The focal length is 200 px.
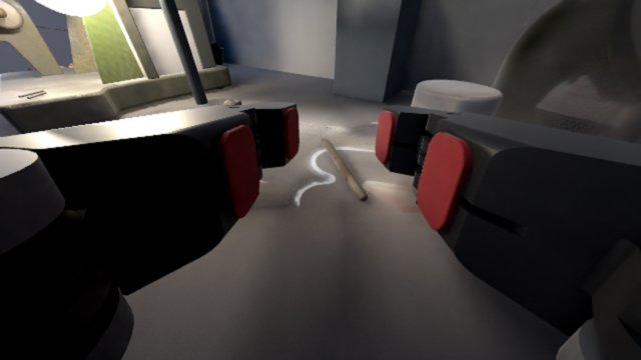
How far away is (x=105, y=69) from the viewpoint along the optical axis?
1.006 ft

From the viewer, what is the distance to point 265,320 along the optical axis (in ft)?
0.32

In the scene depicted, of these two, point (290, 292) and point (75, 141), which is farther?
point (290, 292)

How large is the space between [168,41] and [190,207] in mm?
457

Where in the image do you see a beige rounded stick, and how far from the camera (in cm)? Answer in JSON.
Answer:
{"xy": [338, 160], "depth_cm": 20.2}

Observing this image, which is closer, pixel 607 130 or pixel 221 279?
pixel 221 279

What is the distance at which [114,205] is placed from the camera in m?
0.05

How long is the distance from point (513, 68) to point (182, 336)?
1.240ft

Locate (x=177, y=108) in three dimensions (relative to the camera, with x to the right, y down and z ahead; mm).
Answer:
(-250, -125, 351)

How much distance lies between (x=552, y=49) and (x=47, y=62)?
737 mm

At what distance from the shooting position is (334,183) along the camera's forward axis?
0.18 m

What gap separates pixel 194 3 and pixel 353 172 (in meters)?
0.45

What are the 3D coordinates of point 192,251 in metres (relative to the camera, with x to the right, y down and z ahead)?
(-0.041, 0.023, 0.064)

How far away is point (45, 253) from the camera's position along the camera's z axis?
0.03m

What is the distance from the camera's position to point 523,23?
318mm

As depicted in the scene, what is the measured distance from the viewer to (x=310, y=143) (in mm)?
248

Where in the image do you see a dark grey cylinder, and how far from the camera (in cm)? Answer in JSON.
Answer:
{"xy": [167, 9], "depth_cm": 28.7}

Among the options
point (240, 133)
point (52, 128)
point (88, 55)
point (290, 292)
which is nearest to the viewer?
point (240, 133)

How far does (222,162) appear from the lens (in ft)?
0.21
